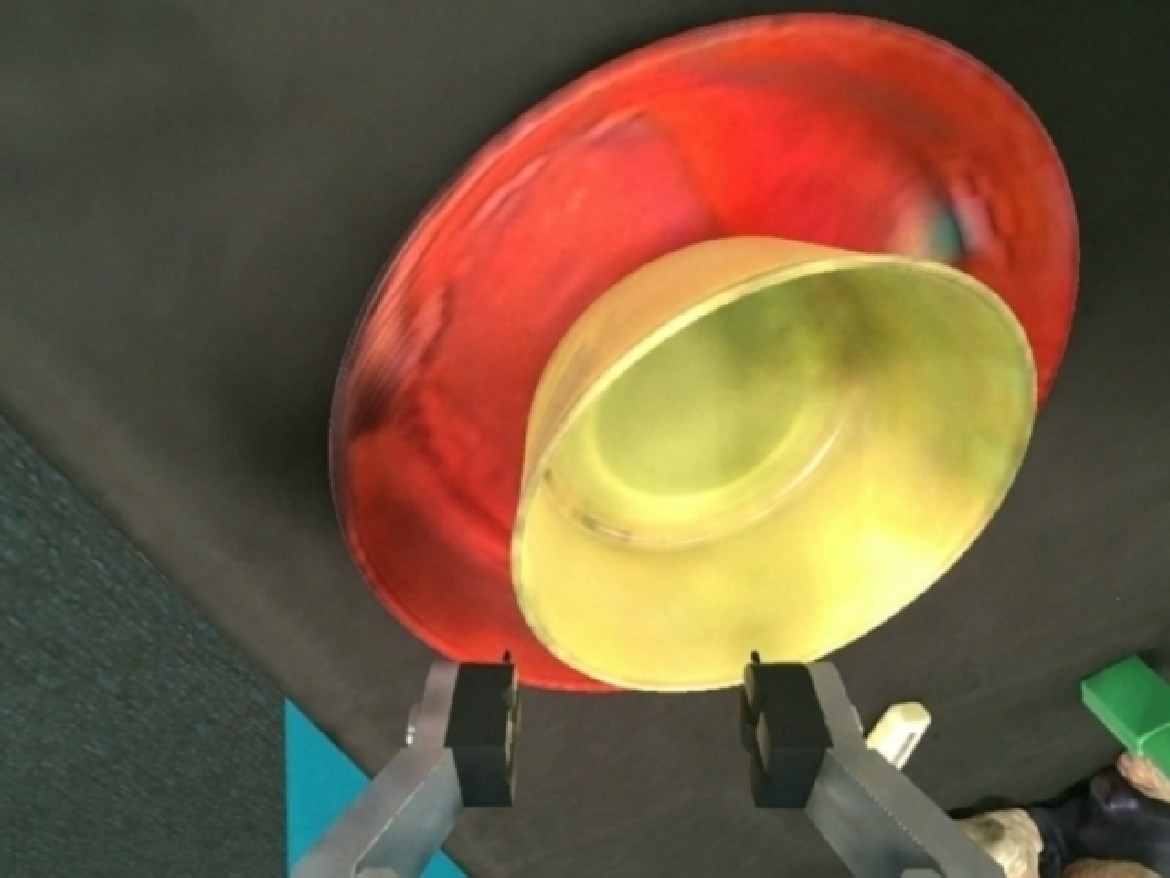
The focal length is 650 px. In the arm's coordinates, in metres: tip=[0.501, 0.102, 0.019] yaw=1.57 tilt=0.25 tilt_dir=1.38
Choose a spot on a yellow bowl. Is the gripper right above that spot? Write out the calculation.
Yellow bowl: pixel (715, 434)
Where the gripper would land: (552, 455)
Offset right in the image ≈ 0.047 m
Offset up in the image ≈ -0.001 m
Image right, in the arm's axes = (cos(yaw), sin(yaw)) = (cos(1.57), sin(1.57)) = (0.001, 1.000)
Image up, in the arm's axes = (-sin(yaw), cos(yaw)) = (-1.000, 0.001)
Move = offset right · image right + offset up · image up = 0.047 · (0.001, 1.000) + (-0.001) · (-1.000, 0.001) = (0.001, 0.047) m
Target = tip + move = (0.501, 0.102) + (0.001, 0.047) = (0.502, 0.149) m
Length of the move = √(0.001² + 0.047²) = 0.047 m
Lined up (within 0.02 m)? 0.047 ≥ 0.02, so no
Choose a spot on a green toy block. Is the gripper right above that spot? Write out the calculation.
Green toy block: pixel (1127, 716)
Where the gripper would land: (552, 455)
Offset right in the image ≈ 0.301 m
Offset up in the image ≈ -0.218 m
Image right, in the arm's axes = (cos(yaw), sin(yaw)) = (cos(1.57), sin(1.57)) = (0.001, 1.000)
Image up, in the arm's axes = (-sin(yaw), cos(yaw)) = (-1.000, 0.001)
Move = offset right · image right + offset up · image up = 0.301 · (0.001, 1.000) + (-0.218) · (-1.000, 0.001) = (0.218, 0.301) m
Target = tip + move = (0.501, 0.102) + (0.218, 0.301) = (0.719, 0.403) m
Length of the move = √(0.218² + 0.301²) = 0.372 m
Lined up (within 0.02 m)? 0.372 ≥ 0.02, so no
